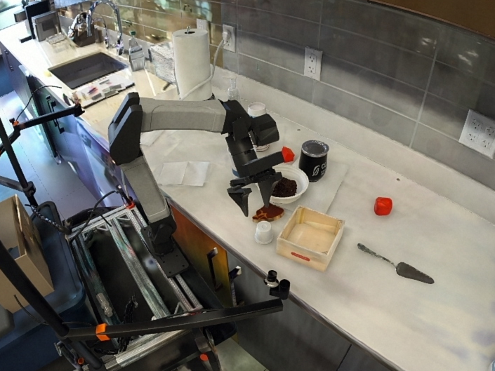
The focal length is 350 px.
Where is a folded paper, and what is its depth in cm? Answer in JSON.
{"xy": [203, 169], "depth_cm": 114.1}
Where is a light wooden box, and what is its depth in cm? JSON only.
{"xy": [319, 233], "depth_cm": 94.3}
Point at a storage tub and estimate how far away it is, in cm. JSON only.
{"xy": [23, 348], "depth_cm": 58.1}
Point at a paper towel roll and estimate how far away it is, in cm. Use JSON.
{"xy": [190, 64], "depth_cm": 129.6}
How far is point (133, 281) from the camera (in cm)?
90.9
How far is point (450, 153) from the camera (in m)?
1.00
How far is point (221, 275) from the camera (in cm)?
111.4
